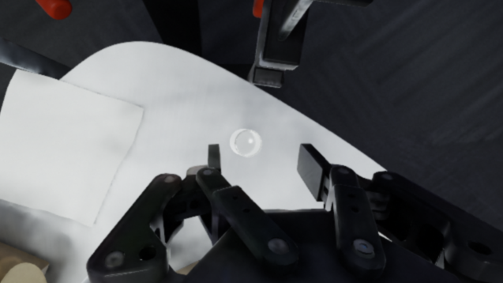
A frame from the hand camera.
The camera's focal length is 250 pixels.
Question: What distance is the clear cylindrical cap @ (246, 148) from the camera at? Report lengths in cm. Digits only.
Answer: 19.6

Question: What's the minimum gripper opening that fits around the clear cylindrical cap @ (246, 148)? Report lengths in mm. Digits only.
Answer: 21

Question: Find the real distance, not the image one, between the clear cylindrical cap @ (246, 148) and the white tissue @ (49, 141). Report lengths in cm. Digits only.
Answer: 17.8

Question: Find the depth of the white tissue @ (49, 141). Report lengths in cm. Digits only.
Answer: 22.5

